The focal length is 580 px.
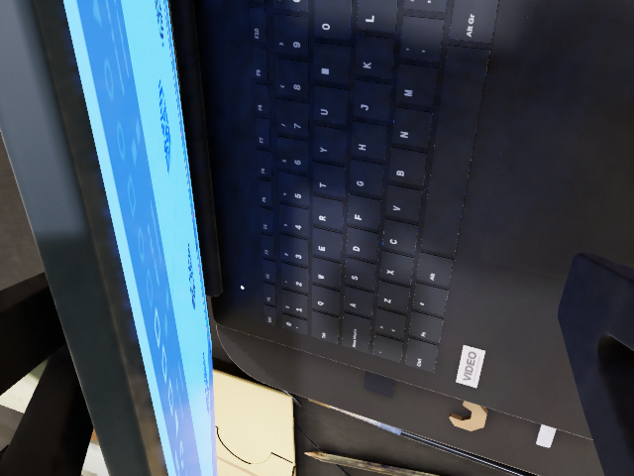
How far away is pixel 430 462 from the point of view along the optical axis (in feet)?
1.288

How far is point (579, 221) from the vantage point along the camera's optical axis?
0.238 metres

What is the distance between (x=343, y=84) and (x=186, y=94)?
0.077m

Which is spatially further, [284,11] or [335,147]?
[335,147]

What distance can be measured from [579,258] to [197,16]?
0.704ft

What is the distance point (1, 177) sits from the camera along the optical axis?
1.364ft

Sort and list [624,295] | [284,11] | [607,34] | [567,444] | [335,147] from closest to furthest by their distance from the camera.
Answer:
[624,295] → [607,34] → [284,11] → [335,147] → [567,444]

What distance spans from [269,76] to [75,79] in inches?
8.01

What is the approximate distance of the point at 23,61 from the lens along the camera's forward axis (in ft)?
0.172

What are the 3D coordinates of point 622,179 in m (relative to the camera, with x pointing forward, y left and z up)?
(0.223, -0.118, 0.022)

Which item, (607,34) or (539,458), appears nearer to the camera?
(607,34)

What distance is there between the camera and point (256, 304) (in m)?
0.340

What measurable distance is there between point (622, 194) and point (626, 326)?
16.5 cm

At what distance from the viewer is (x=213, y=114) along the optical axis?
0.925ft

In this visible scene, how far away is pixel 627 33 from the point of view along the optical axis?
0.197 m

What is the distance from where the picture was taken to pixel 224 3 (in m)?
0.250

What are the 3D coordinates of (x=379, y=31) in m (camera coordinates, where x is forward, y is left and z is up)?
(0.230, -0.025, 0.082)
